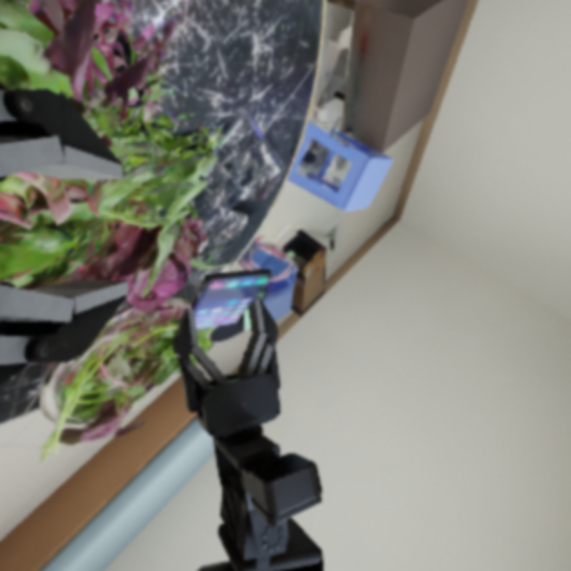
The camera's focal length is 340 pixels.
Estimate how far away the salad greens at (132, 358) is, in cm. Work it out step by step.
True size ≈ 24.3 cm
Opposite edges: (72, 444), (171, 305)
Size in the image = √((171 - 72)² + (444 - 305)²) = 171 px
Distance from the camera = focal length × true size / size in the image = 340 × 24.3 / 171 = 48.3 cm
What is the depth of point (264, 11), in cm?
38.4
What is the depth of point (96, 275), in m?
0.358
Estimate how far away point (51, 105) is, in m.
0.109
